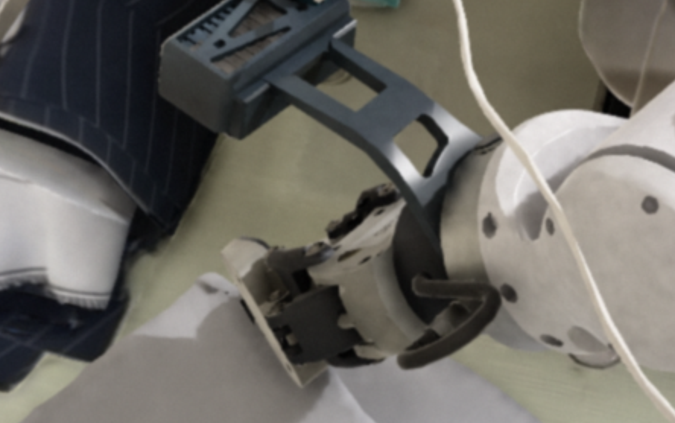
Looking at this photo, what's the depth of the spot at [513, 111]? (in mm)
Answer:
1111 millimetres
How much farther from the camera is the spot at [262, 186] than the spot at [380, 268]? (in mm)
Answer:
258 millimetres
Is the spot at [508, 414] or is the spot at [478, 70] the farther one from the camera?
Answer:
the spot at [478, 70]
